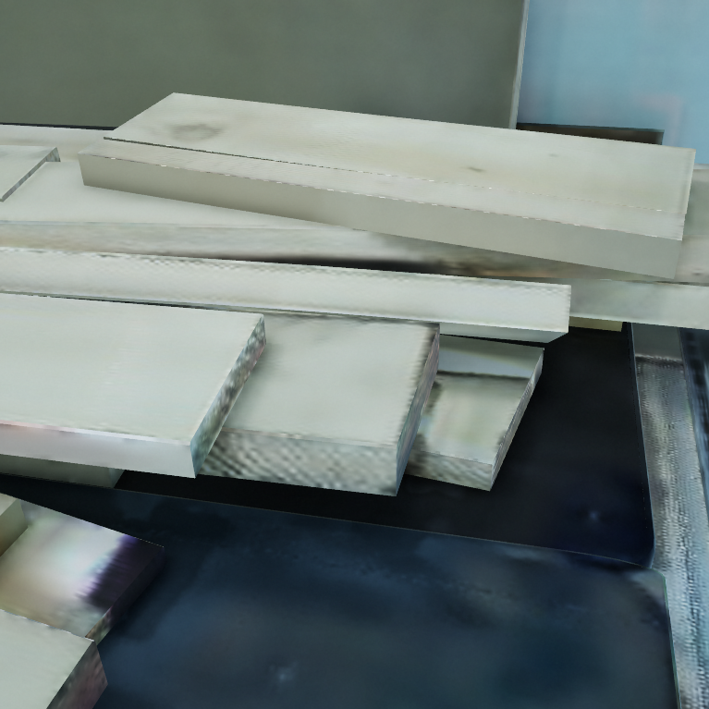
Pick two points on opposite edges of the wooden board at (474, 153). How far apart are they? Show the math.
Real size ≈ 23.8 cm
Edge pixels: (146, 109), (690, 183)
Apparent size = √((690 - 146)² + (183 - 109)²) = 549 px
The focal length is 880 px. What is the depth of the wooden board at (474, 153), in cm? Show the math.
Depth = focal length × real size / apparent size = 880 × 23.8 / 549 = 38.1 cm
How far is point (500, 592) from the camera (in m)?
0.25
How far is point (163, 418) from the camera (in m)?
0.23
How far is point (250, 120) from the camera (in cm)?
39.2
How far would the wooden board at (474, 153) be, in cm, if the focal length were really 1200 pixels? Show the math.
Depth = focal length × real size / apparent size = 1200 × 23.8 / 549 = 52.0 cm
